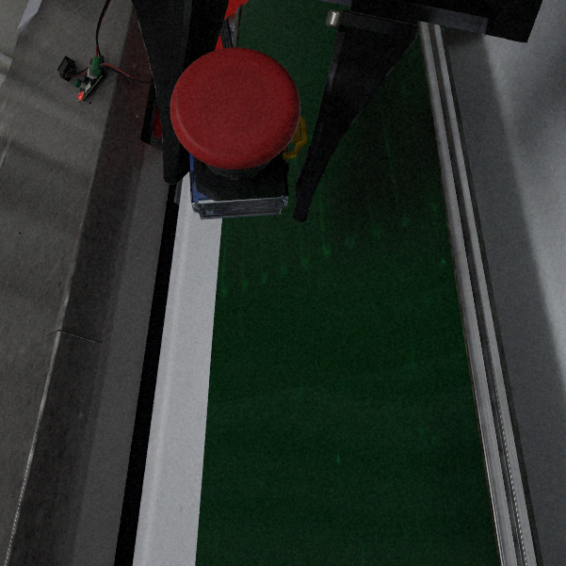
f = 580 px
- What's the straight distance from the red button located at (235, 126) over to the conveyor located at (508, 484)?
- Around 14.6 cm.
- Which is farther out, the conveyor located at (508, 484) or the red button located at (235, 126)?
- The conveyor.
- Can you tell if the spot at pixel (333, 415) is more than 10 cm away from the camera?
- Yes.
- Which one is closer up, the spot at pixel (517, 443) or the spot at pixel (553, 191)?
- The spot at pixel (517, 443).
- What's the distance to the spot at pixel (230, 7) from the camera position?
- Around 60.8 cm.
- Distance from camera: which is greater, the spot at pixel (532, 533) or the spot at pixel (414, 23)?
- The spot at pixel (532, 533).
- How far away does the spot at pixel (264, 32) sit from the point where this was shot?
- Around 39.5 cm.
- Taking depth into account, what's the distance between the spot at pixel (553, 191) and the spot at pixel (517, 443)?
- Around 12.8 cm.
